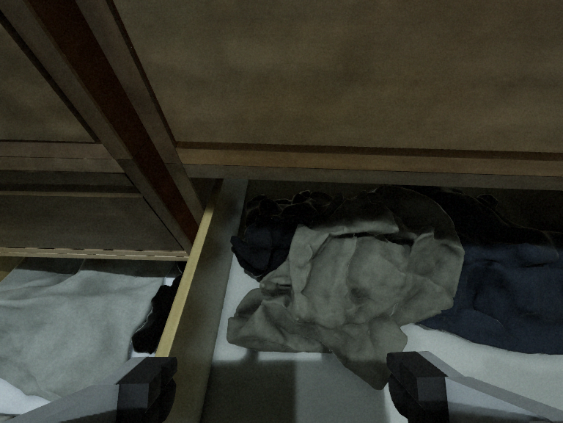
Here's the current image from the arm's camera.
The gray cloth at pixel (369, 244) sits 277 millimeters from the camera.
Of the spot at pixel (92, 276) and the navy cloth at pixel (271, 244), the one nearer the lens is the navy cloth at pixel (271, 244).
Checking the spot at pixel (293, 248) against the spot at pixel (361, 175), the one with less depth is the spot at pixel (361, 175).
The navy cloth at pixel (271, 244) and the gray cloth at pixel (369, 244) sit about 131 millimeters from each other.
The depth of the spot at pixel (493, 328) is 285 millimeters.
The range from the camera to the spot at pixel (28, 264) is 568 millimeters.
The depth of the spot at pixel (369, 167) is 219 millimeters.
